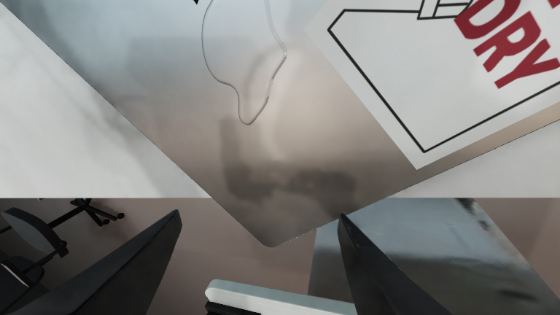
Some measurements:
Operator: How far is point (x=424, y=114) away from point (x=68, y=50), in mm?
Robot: 223 millimeters
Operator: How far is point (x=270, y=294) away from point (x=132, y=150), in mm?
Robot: 257 millimeters
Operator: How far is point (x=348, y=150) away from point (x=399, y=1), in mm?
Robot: 65 millimeters
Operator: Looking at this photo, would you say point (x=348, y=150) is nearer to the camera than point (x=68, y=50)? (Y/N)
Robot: Y
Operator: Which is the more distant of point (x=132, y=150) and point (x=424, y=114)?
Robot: point (x=132, y=150)
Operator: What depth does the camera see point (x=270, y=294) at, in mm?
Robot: 264 millimeters
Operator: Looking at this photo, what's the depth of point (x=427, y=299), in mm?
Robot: 61 millimeters
